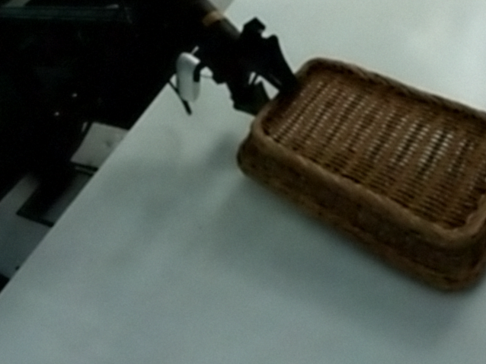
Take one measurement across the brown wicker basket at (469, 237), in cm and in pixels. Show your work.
Actual span: about 18.3 cm
Opposite edges: (345, 236), (427, 92)
Span in the image = sqrt((427 - 345)^2 + (236 - 92)^2) = 166 px
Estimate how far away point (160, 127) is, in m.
0.68
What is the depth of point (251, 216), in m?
0.51
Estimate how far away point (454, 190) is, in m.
0.38
